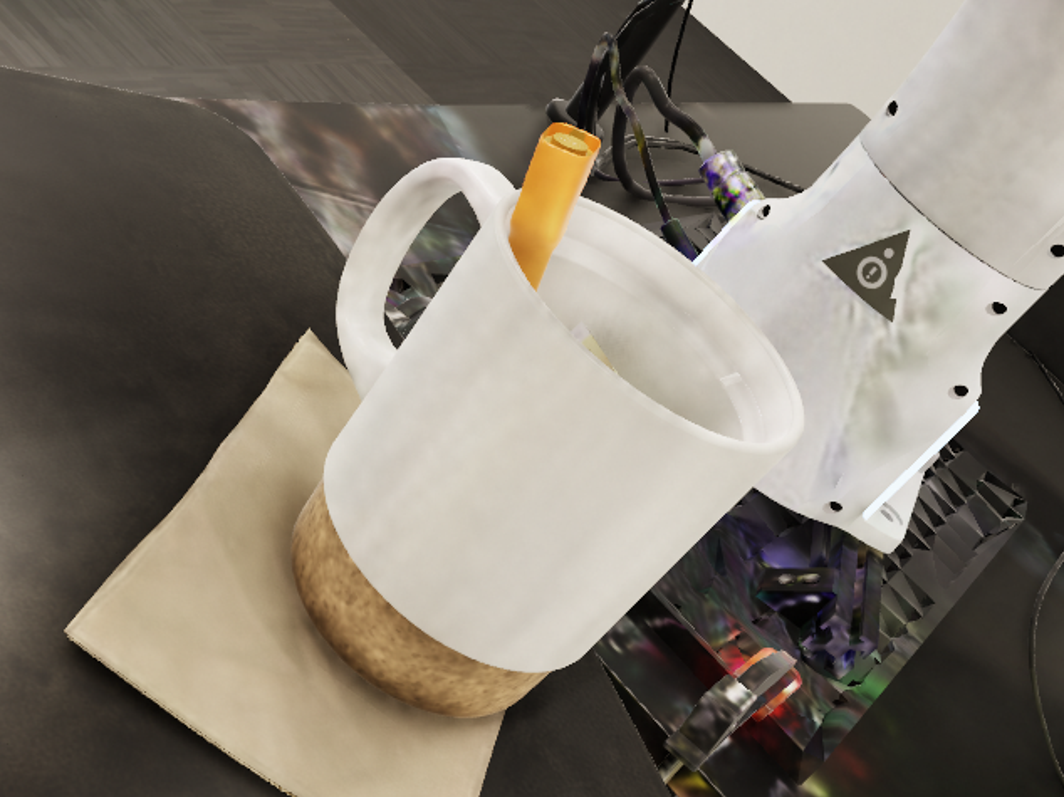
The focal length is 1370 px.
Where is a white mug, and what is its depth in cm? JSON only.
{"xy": [500, 475], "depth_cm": 30.4}
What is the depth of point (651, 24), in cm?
93.5
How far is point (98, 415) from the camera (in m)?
0.372
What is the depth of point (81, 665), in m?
0.310
